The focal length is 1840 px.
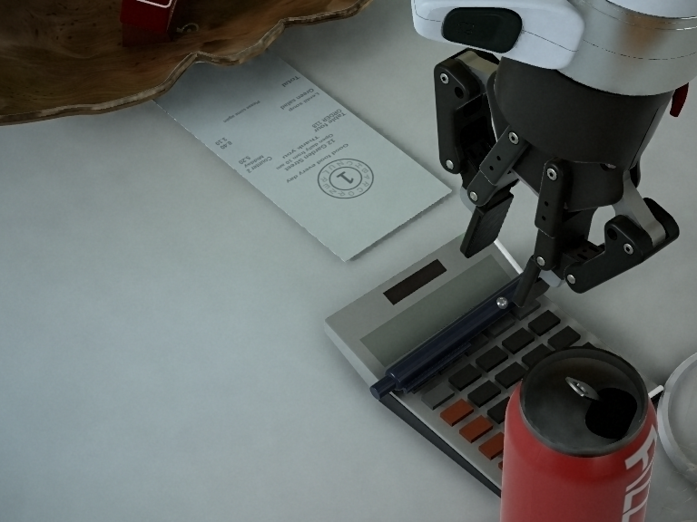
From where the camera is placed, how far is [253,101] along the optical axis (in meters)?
1.08

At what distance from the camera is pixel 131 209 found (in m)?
1.03

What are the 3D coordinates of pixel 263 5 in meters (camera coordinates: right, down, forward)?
(-0.051, -0.155, 1.112)

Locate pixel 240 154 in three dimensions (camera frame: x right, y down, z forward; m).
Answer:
(-0.062, -0.061, 1.054)

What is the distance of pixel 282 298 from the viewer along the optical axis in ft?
3.22

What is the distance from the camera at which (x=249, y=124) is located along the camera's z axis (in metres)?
1.07

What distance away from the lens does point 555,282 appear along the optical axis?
34.21 inches

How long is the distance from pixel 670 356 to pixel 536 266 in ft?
0.39

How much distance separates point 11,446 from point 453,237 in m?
0.26

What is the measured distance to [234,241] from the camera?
3.321 ft

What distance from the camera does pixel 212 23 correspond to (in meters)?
1.11

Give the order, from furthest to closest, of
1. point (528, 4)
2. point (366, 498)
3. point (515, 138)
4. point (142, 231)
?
point (142, 231) → point (366, 498) → point (515, 138) → point (528, 4)

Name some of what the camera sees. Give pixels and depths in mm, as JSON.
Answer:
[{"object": "red soda can", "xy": [601, 461], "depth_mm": 764}, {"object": "dark pen", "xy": [405, 376], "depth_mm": 911}, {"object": "white paper slip", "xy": [310, 163], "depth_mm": 1047}]

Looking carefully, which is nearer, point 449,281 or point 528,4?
point 528,4

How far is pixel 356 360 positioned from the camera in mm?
929

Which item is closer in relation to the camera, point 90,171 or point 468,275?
point 468,275

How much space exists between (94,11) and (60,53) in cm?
4.4

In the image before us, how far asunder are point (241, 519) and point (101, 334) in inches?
5.62
